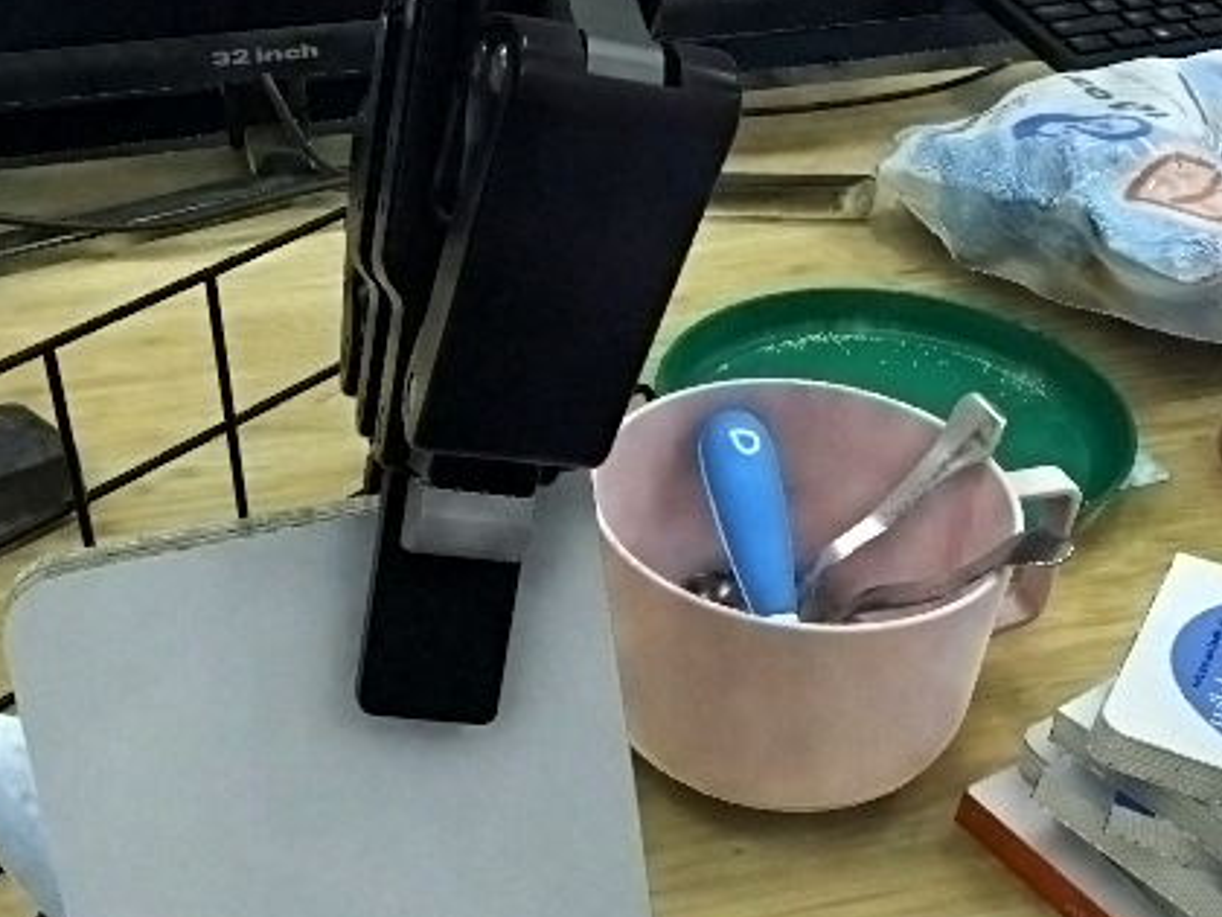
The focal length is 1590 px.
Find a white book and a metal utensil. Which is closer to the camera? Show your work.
White book: at (173, 732), depth ≈ 23.8 cm
Metal utensil: at (1054, 548), depth ≈ 42.4 cm
Comparison: 23.8 < 42.4
Answer: white book
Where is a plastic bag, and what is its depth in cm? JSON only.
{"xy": [1141, 202], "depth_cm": 65.9}
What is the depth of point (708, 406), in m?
0.519
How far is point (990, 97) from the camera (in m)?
0.933
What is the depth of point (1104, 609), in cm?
56.1
